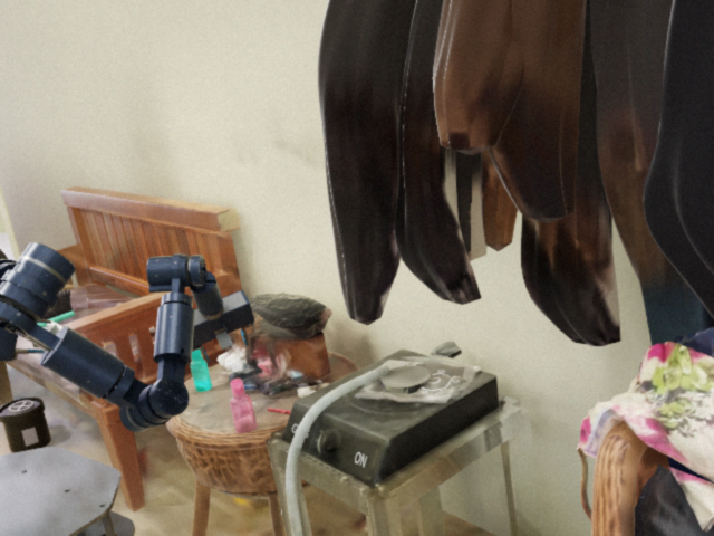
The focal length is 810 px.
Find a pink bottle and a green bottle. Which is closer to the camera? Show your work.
Pink bottle: at (247, 413), depth ~ 189.4 cm
Green bottle: at (195, 363), depth ~ 215.3 cm
Depths: 189.4 < 215.3
Closer to the camera: pink bottle
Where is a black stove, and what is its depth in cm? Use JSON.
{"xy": [374, 444], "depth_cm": 156.6}
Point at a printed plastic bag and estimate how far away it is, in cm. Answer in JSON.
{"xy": [450, 379], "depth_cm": 173.9}
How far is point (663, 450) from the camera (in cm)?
101.7
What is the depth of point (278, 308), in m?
2.085
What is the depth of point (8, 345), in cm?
247.3
